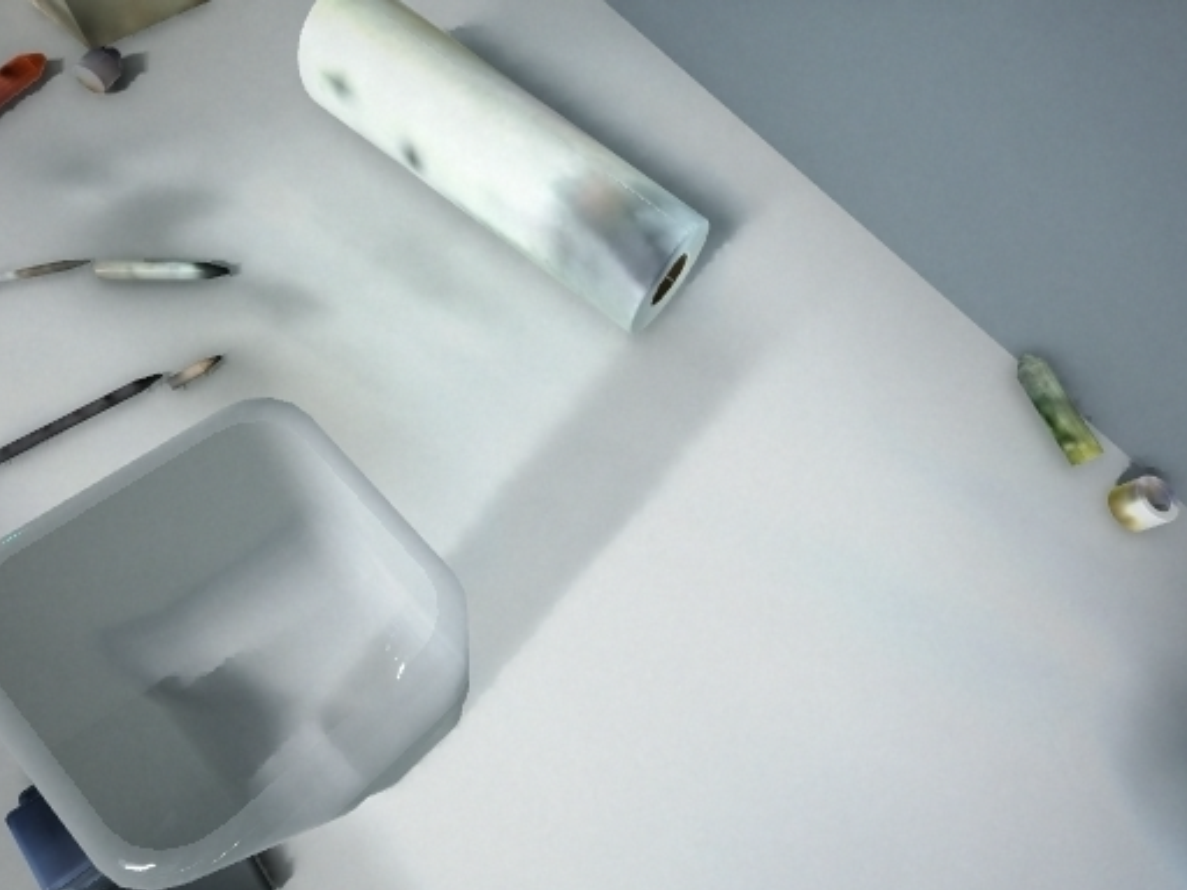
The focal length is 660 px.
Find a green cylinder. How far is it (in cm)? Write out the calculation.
Position in the image: (1041, 393)
Edges: (1021, 355), (1088, 460)
Size in the image = √((1088 − 1021)² + (460 − 355)²) = 125 px
Physical size ≈ 10.5 cm
Distance from the camera = focal length × physical size ÷ size in the image = 660 × 10.5 ÷ 125 = 55.4 cm
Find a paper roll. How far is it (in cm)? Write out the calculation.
Position in the image: (472, 110)
Edges: (309, 14), (680, 284)
Size in the image = √((680 − 309)² + (284 − 14)²) = 459 px
Physical size ≈ 32.0 cm
Distance from the camera = focal length × physical size ÷ size in the image = 660 × 32.0 ÷ 459 = 46.0 cm
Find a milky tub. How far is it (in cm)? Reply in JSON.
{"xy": [133, 693], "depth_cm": 17.6}
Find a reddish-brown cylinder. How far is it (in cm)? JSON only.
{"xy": [31, 63], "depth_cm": 48.7}
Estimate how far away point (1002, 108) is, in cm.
49.6
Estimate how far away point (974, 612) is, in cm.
49.3
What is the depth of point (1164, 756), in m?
0.480
